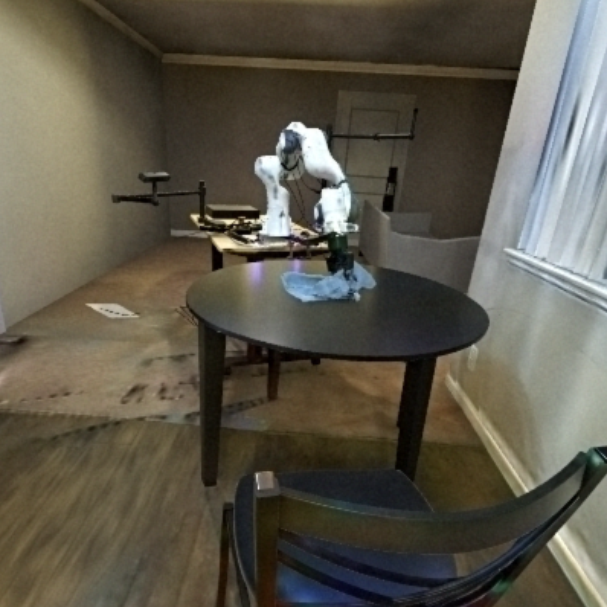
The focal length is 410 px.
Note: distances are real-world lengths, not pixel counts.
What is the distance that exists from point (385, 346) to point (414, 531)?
711 mm

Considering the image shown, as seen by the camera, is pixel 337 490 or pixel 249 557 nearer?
pixel 249 557

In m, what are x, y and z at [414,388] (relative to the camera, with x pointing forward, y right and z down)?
(1.203, 0.319, 0.246)

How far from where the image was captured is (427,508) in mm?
942

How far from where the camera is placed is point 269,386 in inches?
85.27

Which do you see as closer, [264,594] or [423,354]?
[264,594]

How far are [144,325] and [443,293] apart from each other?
7.241 ft

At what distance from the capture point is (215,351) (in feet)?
4.522

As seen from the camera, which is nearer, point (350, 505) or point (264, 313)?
point (350, 505)

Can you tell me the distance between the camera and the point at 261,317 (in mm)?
1262

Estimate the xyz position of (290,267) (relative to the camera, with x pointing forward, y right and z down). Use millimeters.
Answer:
(1888, -61, -162)

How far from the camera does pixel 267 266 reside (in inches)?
74.33

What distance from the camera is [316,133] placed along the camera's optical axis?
1.715 m

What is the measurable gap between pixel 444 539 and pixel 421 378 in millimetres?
772

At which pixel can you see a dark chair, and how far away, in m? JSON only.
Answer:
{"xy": [314, 534], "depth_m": 0.432}

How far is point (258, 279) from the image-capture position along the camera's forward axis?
1663 millimetres

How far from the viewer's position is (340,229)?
155.6cm

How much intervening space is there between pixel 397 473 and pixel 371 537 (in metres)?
0.669

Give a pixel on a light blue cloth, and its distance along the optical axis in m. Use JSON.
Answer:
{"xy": [333, 285], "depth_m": 1.511}
